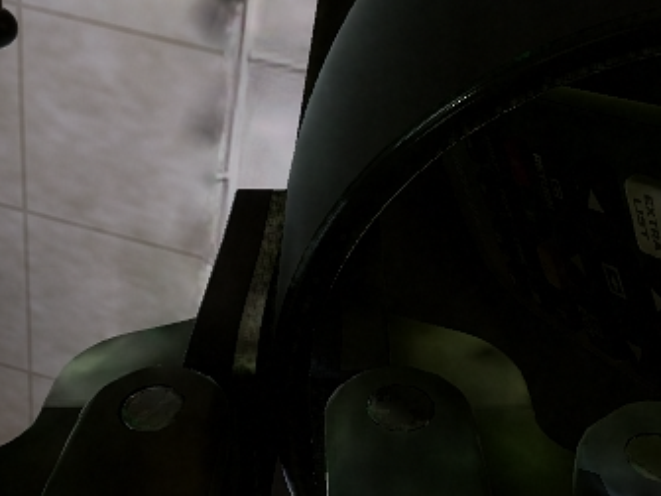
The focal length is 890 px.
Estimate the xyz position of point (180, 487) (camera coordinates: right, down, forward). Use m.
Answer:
(-0.010, 0.016, 0.063)

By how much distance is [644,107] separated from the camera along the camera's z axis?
109 mm

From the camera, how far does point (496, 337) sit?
0.170 meters

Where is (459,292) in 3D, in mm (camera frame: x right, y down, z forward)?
(25, 8, 171)

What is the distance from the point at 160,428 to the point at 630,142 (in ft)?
0.208

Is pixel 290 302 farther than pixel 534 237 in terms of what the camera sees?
No

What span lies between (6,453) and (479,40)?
5.2cm

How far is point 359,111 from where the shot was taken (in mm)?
86

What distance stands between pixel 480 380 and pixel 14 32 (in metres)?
0.439

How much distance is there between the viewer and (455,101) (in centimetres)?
7.2

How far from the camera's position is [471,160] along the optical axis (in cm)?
14.9

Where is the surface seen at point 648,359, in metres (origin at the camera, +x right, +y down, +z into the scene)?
(0.043, 0.015, 0.119)

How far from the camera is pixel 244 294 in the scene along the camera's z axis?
0.088 m

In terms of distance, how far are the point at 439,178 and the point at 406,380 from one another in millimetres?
107

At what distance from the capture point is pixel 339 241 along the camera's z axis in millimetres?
80

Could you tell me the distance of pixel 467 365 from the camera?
0.274 ft

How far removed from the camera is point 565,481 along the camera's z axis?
0.071 meters

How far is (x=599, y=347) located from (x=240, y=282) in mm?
66

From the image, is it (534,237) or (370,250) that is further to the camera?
(534,237)
